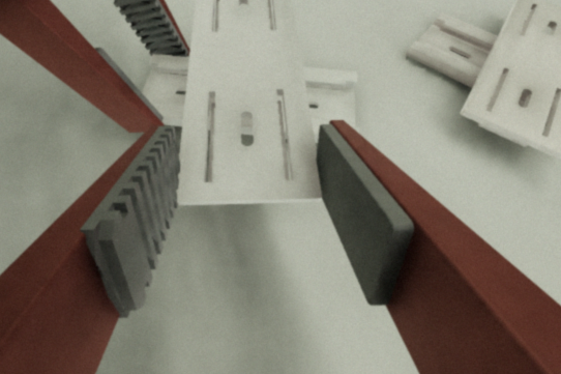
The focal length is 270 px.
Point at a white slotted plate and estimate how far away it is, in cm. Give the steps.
Pixel: (234, 64)
Edge pixels: (186, 91), (306, 86)
Size in pixels = sqrt((306 - 186)^2 + (91 - 86)^2) = 120 px
Actual size ≈ 4.1 cm
Distance from the camera = focal length * actual size / size in pixels = 270 * 4.1 / 120 = 9.2 cm
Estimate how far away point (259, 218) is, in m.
0.119
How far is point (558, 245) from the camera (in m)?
0.109
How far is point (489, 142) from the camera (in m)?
0.132
